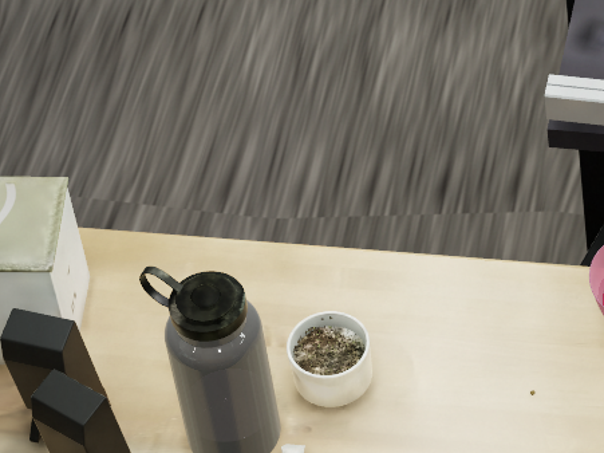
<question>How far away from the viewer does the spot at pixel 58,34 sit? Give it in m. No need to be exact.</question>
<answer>4.7</answer>
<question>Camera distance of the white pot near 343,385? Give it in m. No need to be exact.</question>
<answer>2.9</answer>
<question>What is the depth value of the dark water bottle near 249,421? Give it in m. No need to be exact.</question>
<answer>2.9</answer>
